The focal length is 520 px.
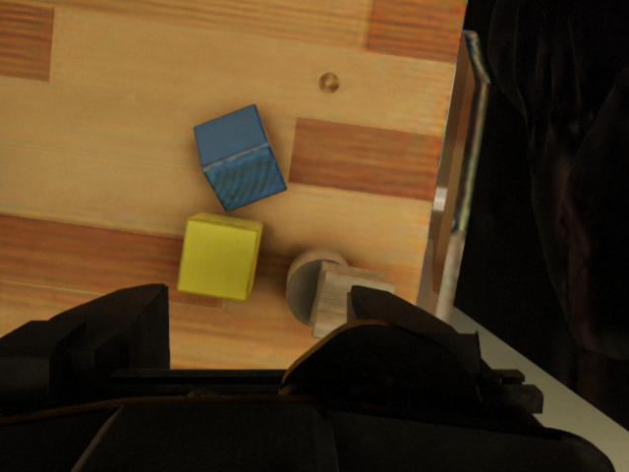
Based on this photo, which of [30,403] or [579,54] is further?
[579,54]

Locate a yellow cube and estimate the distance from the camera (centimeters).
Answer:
(230, 269), 20.3 centimeters

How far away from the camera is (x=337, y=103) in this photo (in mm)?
225

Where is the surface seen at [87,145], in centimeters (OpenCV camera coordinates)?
(-9.9, -4.0, 22.3)

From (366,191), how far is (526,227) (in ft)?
0.958

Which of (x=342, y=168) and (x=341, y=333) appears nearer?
(x=341, y=333)

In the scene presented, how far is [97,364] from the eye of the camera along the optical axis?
8.5 cm

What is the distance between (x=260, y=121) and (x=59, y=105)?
89mm

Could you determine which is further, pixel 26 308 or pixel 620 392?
pixel 620 392

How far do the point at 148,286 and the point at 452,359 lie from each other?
7.9cm

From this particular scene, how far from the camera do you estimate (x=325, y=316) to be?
183 millimetres

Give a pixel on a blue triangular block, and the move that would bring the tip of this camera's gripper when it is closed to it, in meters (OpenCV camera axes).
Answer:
(241,146), offset (-0.015, -0.058, 0.077)

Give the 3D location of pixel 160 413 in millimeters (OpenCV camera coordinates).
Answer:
(-19, 21, 62)

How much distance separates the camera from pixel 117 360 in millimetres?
92

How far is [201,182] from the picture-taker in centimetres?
22.7

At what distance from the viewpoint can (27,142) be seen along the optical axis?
0.729ft

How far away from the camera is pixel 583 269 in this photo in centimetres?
33.1

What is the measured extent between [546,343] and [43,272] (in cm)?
38.0

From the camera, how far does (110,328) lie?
3.70 inches
